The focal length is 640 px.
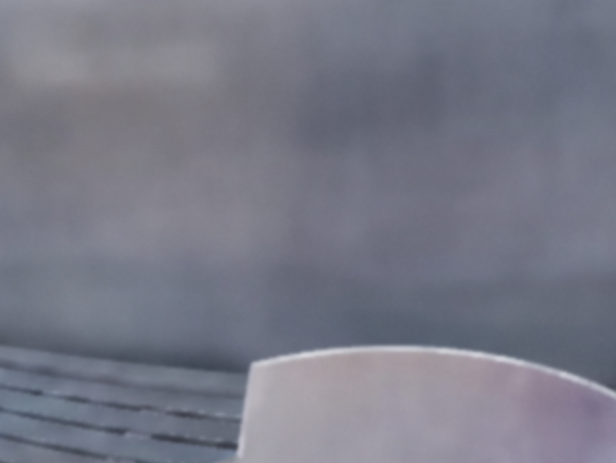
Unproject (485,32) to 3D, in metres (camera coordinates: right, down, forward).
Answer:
(0.032, -0.036, 0.108)

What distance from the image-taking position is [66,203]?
13.6cm

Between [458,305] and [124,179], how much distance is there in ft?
0.24

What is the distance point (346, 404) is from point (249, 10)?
74 millimetres

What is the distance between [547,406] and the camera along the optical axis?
0.07 metres

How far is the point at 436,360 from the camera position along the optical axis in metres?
0.08

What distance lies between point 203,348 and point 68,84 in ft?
0.21

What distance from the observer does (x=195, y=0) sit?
0.380ft

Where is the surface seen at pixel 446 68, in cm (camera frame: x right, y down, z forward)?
(2.5, -3.0, 11.2)

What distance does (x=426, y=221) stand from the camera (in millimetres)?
122

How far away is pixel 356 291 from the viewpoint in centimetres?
13.0

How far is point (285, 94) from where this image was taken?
0.390ft

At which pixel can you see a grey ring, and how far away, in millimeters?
(495, 444), 78 millimeters

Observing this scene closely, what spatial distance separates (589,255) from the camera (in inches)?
4.64
